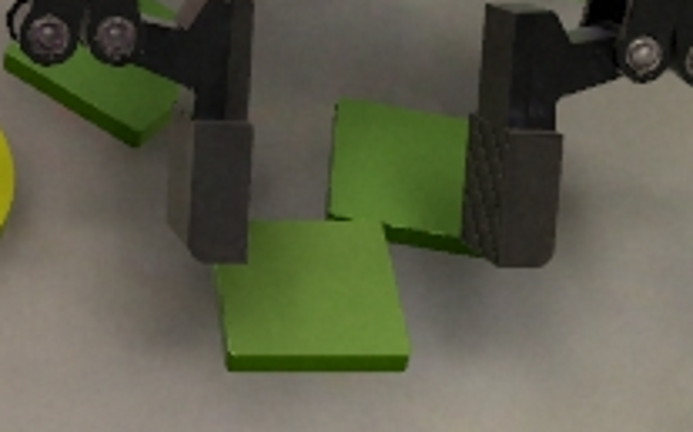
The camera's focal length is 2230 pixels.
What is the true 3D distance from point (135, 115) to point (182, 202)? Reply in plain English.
The segment joining point (135, 115) and point (182, 202) has a length of 0.046 metres.
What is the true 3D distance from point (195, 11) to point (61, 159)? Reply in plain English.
The segment joining point (195, 11) and point (61, 159) has a length of 0.053 metres.
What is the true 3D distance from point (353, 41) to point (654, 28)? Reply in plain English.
The segment joining point (353, 41) and point (654, 28) has a length of 0.076 metres.
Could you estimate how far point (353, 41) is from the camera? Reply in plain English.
The estimated depth of point (353, 41) from the camera is 0.358 metres.
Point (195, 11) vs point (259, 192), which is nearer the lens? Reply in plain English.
Comparing point (195, 11) with point (259, 192), the nearer to the camera is point (195, 11).
